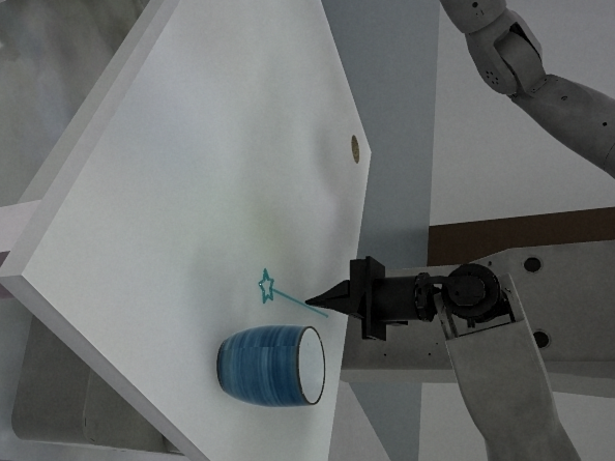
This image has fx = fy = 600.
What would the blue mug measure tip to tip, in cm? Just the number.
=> 11.3
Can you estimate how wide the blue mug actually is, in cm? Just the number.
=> 7.9
